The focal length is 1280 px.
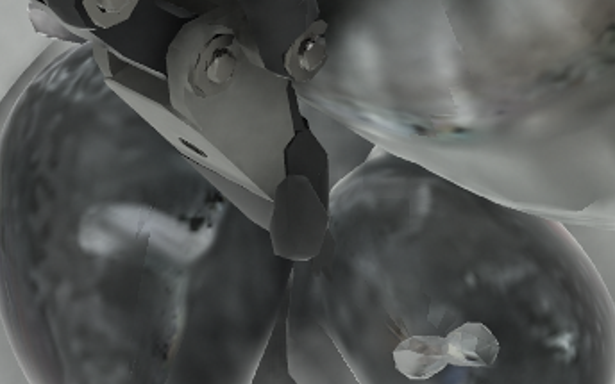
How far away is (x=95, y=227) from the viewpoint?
0.327 meters

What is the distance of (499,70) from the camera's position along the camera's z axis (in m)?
0.171

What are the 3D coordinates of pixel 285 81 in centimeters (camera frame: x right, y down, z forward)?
(-0.3, -1.6, 18.3)

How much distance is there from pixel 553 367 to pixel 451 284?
0.033m

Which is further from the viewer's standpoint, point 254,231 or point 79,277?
point 254,231

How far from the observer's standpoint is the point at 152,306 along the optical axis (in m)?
0.325

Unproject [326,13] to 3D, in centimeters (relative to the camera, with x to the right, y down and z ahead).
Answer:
(0.3, -2.4, 17.4)

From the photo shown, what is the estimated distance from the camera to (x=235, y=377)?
362mm

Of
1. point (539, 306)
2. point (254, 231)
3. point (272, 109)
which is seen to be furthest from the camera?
point (254, 231)

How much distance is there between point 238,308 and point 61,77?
0.079 metres

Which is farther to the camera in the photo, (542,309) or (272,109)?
(542,309)

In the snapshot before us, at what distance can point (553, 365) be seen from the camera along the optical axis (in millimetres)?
310

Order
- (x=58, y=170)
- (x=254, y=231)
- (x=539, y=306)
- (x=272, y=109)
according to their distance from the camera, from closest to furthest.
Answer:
(x=272, y=109)
(x=539, y=306)
(x=58, y=170)
(x=254, y=231)

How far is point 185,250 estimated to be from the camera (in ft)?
1.075

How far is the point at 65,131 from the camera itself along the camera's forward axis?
33.6cm

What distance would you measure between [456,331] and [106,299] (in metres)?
0.090

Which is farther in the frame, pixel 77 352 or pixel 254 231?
pixel 254 231

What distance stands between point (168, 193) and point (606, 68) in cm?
17.3

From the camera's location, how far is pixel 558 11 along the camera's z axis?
167 mm

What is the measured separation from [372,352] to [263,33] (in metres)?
0.160

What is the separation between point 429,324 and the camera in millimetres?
303

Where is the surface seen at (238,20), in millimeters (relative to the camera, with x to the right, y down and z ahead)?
(-9, -23, 171)
